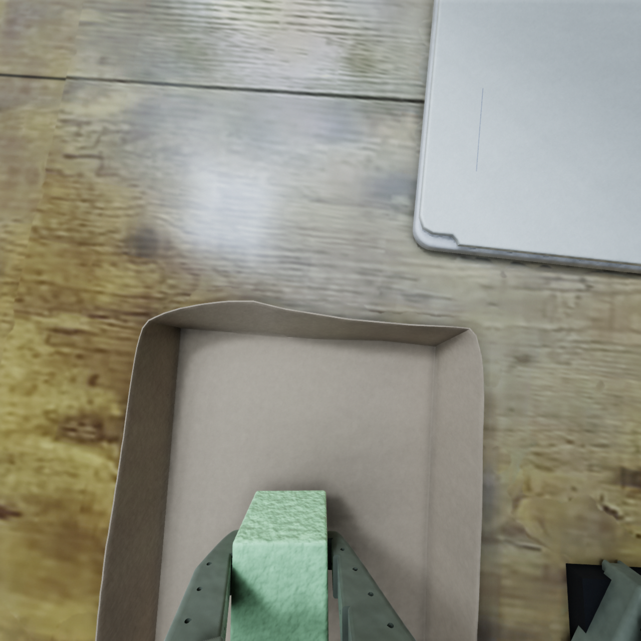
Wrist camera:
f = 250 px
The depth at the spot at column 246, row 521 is 10 cm.
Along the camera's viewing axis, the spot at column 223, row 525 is 14 cm out.
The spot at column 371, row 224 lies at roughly 16 cm from the camera.
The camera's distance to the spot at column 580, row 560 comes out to 14 cm.
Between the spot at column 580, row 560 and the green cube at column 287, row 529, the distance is 17 cm.
